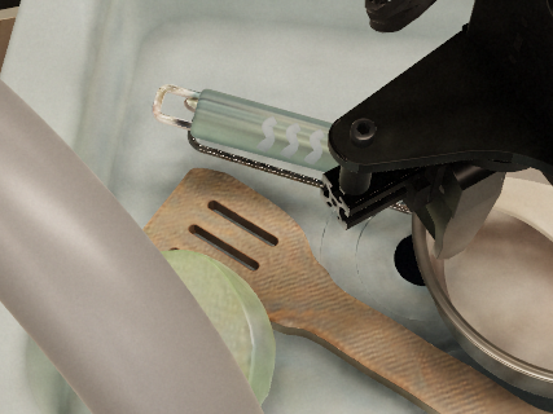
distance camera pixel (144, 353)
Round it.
15cm
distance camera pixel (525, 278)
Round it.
41cm
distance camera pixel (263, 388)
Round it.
36cm
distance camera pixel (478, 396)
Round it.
38cm
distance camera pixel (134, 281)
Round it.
15cm
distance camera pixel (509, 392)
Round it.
38cm
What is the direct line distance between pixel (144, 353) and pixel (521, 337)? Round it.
26cm
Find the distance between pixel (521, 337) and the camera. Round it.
40cm
